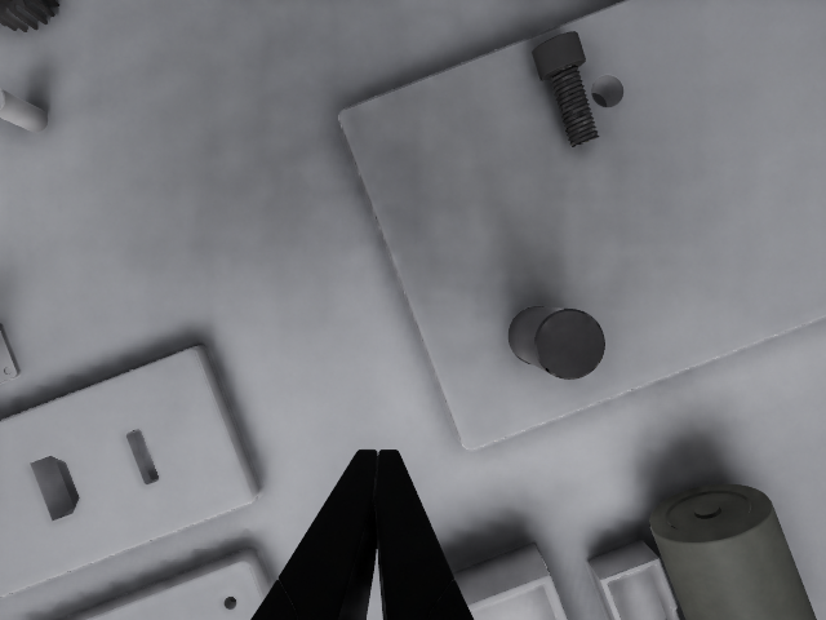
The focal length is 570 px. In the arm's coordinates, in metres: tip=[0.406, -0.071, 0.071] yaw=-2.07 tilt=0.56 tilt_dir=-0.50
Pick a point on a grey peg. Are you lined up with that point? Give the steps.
Grey peg: at (551, 332)
Spot straight below the gripper: (390, 412)
Offset right in the picture: about 0.038 m
Offset up in the picture: about 0.028 m
Picture right, in the arm's axes = (cos(yaw), sin(yaw)) = (cos(-2.07), sin(-2.07)) = (-0.479, -0.878)
Picture up, in the arm's axes = (-sin(yaw), cos(yaw)) = (0.878, -0.479)
Move = offset right * picture right + offset up * picture up = 0.038 * (-0.479, -0.878) + 0.028 * (0.878, -0.479) = (0.006, -0.047) m
Goal = tip + move = (0.406, -0.071) + (0.006, -0.047) = (0.412, -0.118) m
Distance to move = sqrt(0.006^2 + (-0.047)^2) = 0.047 m
Lined up (within 0.02 m)? 0.047 >= 0.02, so no
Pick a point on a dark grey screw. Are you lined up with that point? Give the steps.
Dark grey screw: at (564, 79)
Spot straight below the gripper: (390, 412)
Offset right in the picture: about 0.048 m
Offset up in the picture: about 0.094 m
Picture right, in the arm's axes = (cos(yaw), sin(yaw)) = (cos(-2.07), sin(-2.07)) = (-0.479, -0.878)
Picture up, in the arm's axes = (-sin(yaw), cos(yaw)) = (0.878, -0.479)
Move = offset right * picture right + offset up * picture up = 0.048 * (-0.479, -0.878) + 0.094 * (0.878, -0.479) = (0.060, -0.087) m
Goal = tip + move = (0.406, -0.071) + (0.060, -0.087) = (0.466, -0.158) m
Distance to move = sqrt(0.060^2 + (-0.087)^2) = 0.106 m
Lined up (within 0.02 m)? 0.106 >= 0.02, so no
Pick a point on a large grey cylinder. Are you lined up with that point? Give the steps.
Large grey cylinder: at (701, 526)
Spot straight below the gripper: (390, 412)
Offset right in the picture: about 0.086 m
Offset up in the picture: about -0.027 m
Picture right, in the arm's axes = (cos(yaw), sin(yaw)) = (cos(-2.07), sin(-2.07)) = (-0.479, -0.878)
Picture up, in the arm's axes = (-sin(yaw), cos(yaw)) = (0.878, -0.479)
Move = offset right * picture right + offset up * picture up = 0.086 * (-0.479, -0.878) + (-0.027) * (0.878, -0.479) = (-0.065, -0.063) m
Goal = tip + move = (0.406, -0.071) + (-0.065, -0.063) = (0.341, -0.134) m
Distance to move = sqrt((-0.065)^2 + (-0.063)^2) = 0.091 m
Lined up (within 0.02 m)? 0.091 >= 0.02, so no
